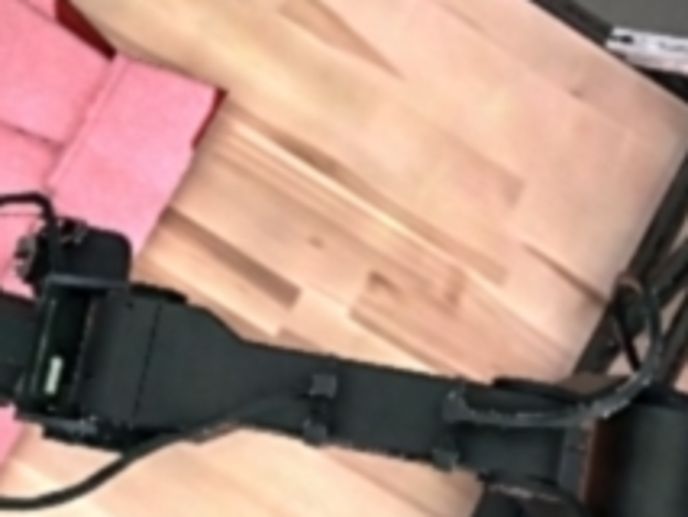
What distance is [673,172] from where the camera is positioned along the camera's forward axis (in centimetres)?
110.4

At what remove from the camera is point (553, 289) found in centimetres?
105.9

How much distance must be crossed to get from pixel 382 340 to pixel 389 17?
264mm

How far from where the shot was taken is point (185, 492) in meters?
0.954

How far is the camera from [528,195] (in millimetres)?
1066

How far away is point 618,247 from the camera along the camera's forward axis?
1080mm

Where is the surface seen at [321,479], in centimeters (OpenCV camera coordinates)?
(-1.8, 16.8, 98.3)

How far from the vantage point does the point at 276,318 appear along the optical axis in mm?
994

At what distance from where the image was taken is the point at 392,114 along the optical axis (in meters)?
1.047

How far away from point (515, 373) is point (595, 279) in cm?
10.6

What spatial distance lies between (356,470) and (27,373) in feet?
1.347

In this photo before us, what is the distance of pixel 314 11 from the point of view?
104.4 centimetres

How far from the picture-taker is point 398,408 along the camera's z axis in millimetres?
587

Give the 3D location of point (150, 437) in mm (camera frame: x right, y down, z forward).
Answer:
(-92, 85, 608)

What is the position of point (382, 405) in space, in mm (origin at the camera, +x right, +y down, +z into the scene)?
(17, 66, 588)
